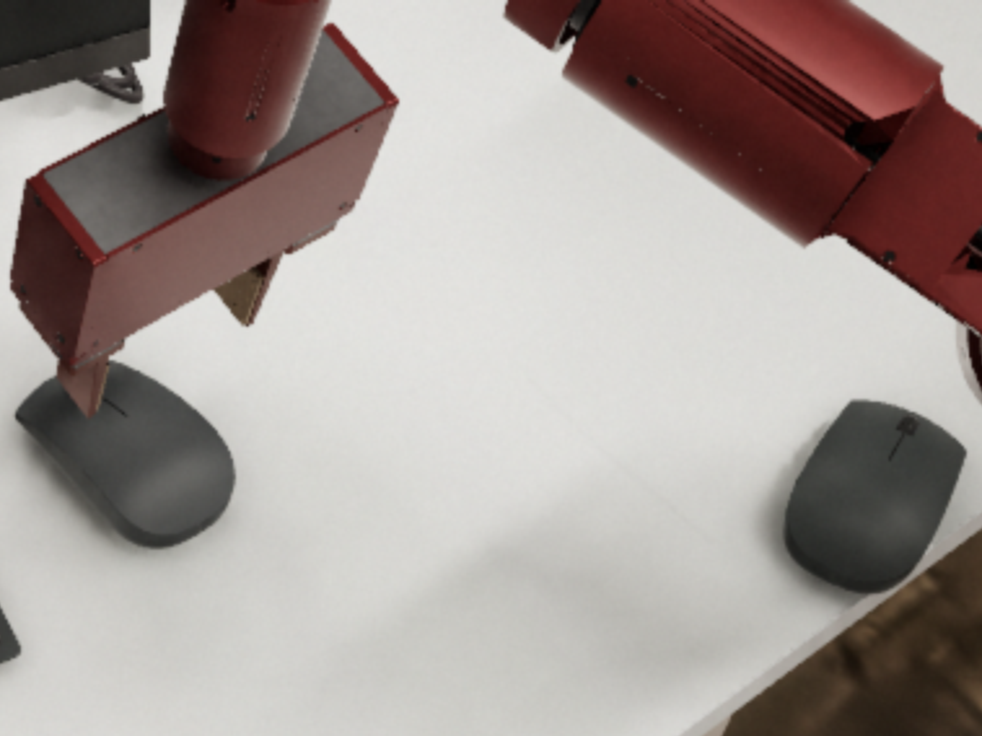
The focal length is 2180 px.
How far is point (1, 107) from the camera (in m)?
1.102
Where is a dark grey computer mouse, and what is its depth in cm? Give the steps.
Location: (853, 504)
Opposite edges: (806, 464), (937, 530)
Span in the image = √((937 - 806)² + (530 - 464)²) = 147 px
Real span ≈ 6.2 cm
Distance = focal length × real span / span in the image = 2180 × 6.2 / 147 = 91.9 cm
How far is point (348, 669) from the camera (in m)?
0.914
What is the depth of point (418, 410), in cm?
99.8
